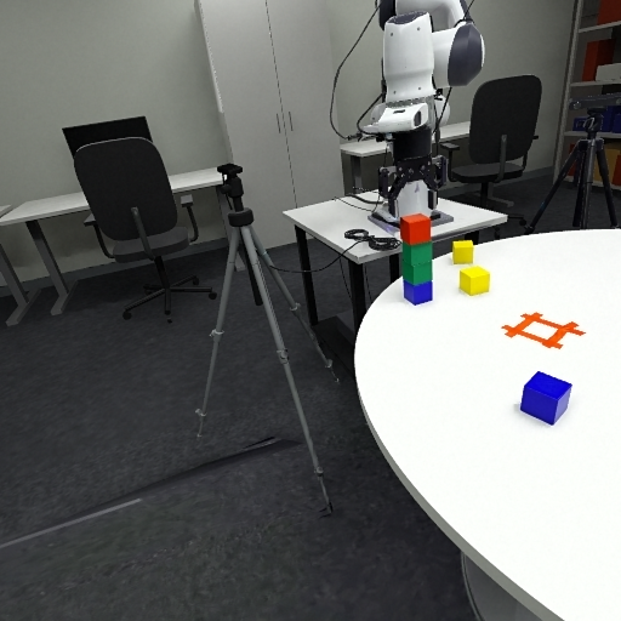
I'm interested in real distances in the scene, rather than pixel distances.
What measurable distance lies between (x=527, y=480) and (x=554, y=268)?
68.5cm

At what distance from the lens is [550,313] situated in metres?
0.85

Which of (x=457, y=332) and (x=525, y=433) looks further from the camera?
(x=457, y=332)

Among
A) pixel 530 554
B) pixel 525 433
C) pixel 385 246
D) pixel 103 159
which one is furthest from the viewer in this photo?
pixel 103 159

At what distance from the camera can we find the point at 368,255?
1310 millimetres

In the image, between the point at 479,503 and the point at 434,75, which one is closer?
the point at 479,503

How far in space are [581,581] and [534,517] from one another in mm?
73

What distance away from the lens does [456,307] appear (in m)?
0.92

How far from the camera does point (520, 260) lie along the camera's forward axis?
1.09m

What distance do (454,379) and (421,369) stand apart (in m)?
0.06

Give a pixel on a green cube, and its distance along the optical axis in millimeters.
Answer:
(423, 254), 897 millimeters

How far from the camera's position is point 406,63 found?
702mm

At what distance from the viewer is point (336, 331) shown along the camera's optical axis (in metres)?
2.09

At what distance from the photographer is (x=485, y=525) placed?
47.4 cm

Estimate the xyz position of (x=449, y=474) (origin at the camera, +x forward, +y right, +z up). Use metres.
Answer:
(0.540, 0.183, -0.216)

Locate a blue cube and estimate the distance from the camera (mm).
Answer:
(543,403), 583 mm

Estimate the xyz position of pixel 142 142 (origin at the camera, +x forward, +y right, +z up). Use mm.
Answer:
(2216, -906, 906)

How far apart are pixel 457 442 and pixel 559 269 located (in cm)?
65.5

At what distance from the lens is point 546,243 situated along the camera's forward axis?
1169 mm

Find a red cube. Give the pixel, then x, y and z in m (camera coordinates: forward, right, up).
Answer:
(409, 228), at (0.858, 0.206, 0.171)
